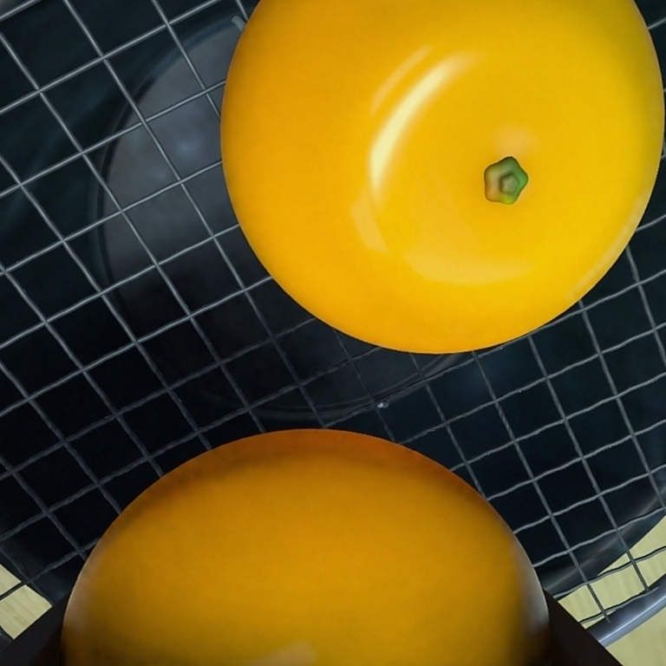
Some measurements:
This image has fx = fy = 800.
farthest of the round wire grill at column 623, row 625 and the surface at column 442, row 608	the round wire grill at column 623, row 625
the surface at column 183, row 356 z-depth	29.6 centimeters
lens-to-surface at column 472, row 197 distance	11.4 centimeters
